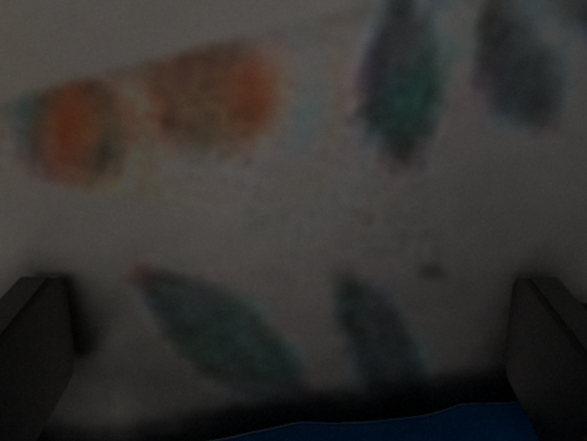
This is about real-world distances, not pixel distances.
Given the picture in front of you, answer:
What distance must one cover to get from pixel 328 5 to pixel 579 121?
4.8 cm

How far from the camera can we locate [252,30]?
4.42 inches

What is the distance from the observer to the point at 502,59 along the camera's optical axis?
0.11 m

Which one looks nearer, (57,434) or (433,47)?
(433,47)

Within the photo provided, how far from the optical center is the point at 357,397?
0.14 m

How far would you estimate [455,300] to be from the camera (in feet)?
0.42

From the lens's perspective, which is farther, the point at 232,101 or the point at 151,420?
the point at 151,420

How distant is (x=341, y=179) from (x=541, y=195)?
0.120 ft

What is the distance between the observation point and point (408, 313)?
13.1cm

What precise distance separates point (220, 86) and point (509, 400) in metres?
0.09

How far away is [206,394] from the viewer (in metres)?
0.14

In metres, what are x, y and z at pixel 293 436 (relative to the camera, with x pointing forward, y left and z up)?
(0.130, 0.000, -0.042)

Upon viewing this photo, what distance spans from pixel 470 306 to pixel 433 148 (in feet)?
0.11

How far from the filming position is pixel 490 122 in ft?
0.39

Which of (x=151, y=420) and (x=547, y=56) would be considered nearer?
(x=547, y=56)

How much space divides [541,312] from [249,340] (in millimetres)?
55

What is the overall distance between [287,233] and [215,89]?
0.096 ft

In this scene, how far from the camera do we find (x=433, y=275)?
128mm

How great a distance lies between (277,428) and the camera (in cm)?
13.2

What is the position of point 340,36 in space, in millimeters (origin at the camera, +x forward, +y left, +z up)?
(113, -8, 31)

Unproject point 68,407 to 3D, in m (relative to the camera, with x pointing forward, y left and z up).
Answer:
(0.139, 0.046, -0.039)
